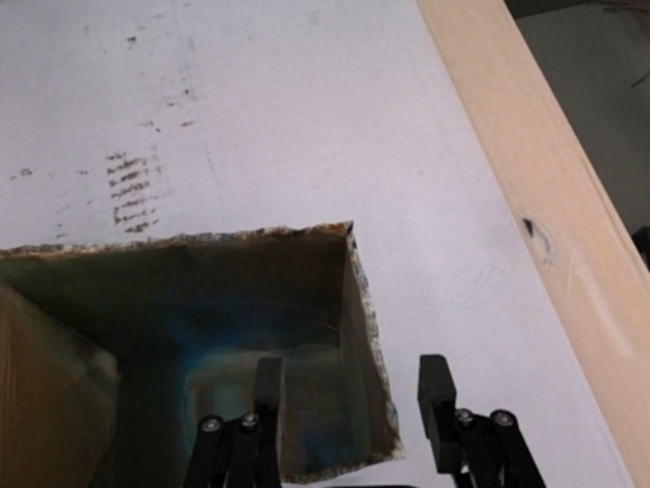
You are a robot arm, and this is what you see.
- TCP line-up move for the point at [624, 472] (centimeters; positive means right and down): 18, 16
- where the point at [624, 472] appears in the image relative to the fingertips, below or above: below
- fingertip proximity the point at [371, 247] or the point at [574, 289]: point at [371, 247]
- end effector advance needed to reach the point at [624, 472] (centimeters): 11
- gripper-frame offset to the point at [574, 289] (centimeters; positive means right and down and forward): 17, 9, 21
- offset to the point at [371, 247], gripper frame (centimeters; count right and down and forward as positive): 3, 7, 23
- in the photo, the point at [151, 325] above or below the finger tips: above
